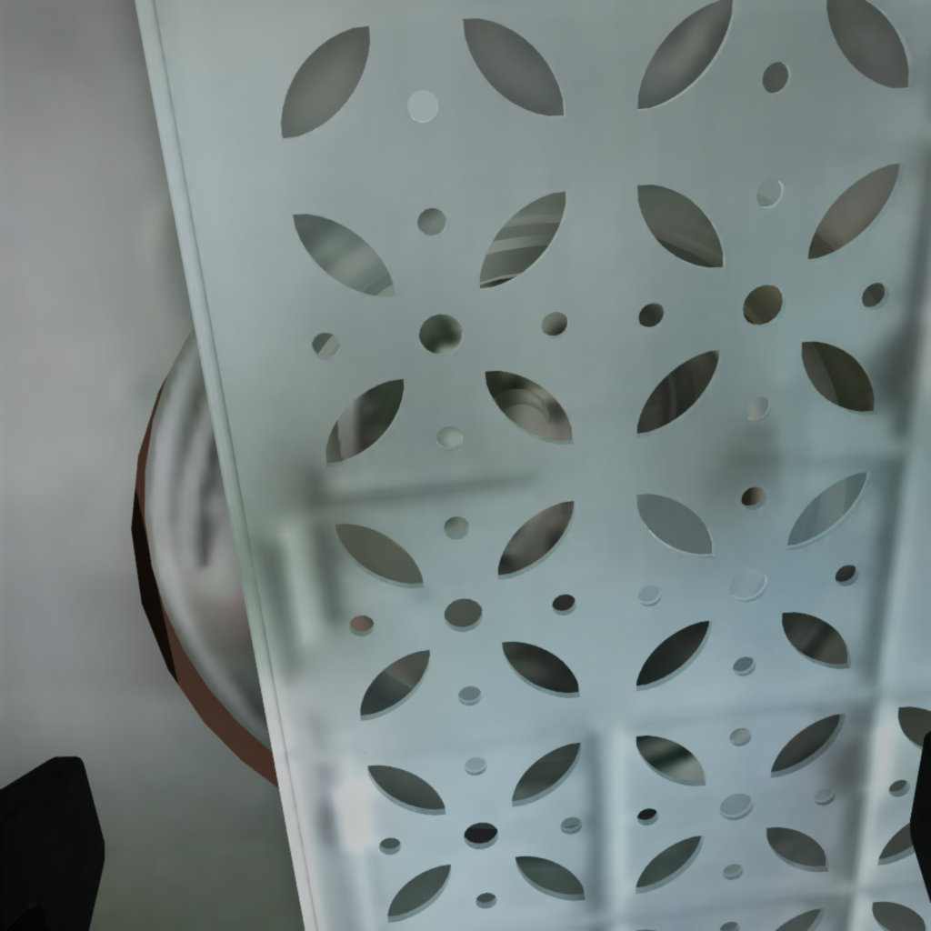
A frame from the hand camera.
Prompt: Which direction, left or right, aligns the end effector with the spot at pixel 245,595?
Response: left

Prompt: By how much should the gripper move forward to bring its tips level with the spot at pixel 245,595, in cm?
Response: 3.0

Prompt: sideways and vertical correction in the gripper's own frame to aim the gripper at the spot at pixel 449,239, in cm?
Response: left: 0.6; up: 5.1

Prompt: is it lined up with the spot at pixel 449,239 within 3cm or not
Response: no

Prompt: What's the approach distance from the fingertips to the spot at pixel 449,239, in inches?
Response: 1.3

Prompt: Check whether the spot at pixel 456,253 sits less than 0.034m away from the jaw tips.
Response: no

